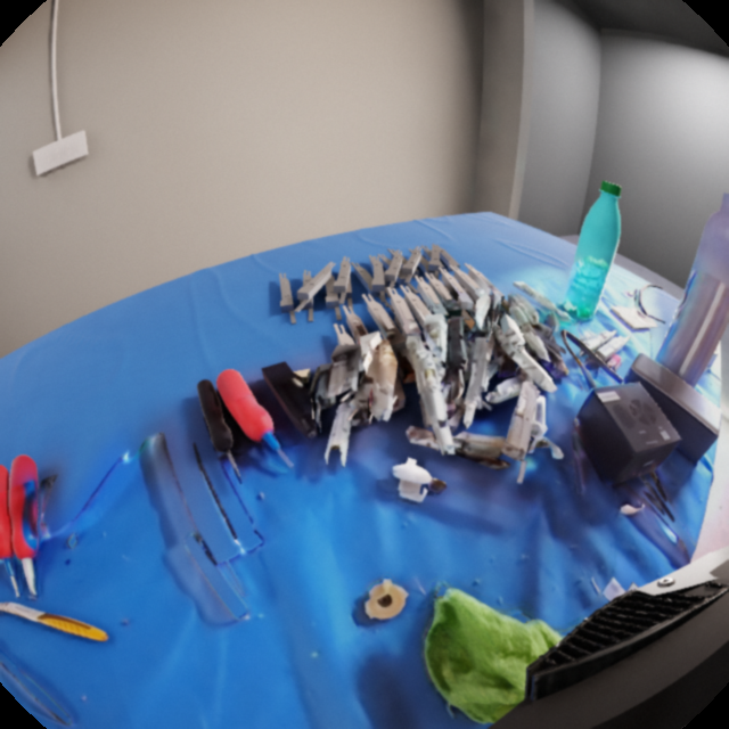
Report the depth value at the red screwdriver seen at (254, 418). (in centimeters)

About 25.1 cm from the camera.

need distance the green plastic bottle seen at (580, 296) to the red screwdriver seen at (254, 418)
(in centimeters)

That's roughly 45.7 cm.

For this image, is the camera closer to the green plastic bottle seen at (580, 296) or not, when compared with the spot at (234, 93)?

yes

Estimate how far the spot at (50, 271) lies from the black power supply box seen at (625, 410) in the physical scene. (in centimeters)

Roughly 203.1 cm.

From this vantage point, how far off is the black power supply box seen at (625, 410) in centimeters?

That's 22.2 cm.

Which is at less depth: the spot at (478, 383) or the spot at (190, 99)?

The closer one is the spot at (478, 383).

